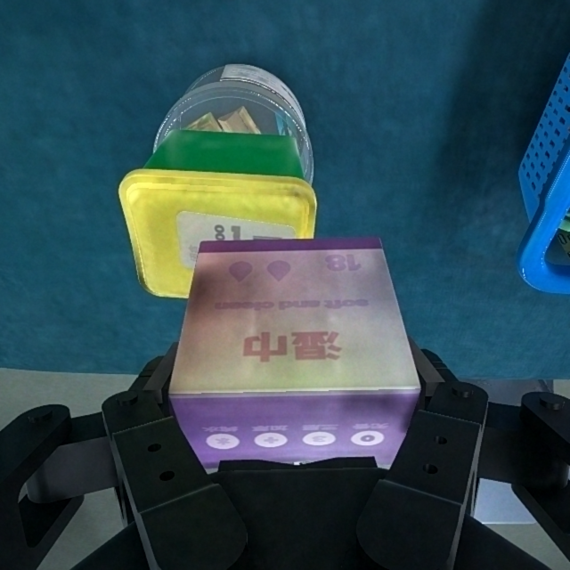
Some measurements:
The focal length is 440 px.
**I need to know: is the point at (399, 123) nearer the camera than the point at (259, 408) is?**
no

**Which is the far one, the point at (232, 413) or the point at (107, 32)?**
Between the point at (232, 413) and the point at (107, 32), the greater distance from the camera belongs to the point at (107, 32).

**How far off is the point at (90, 307) from whoever took this picture? Report lengths in cm.**
The point at (90, 307) lies at roughly 43.7cm from the camera.

**Estimate the camera's range to the point at (325, 124). Report lengths in cm.**
The camera's distance to the point at (325, 124) comes out to 32.7cm.

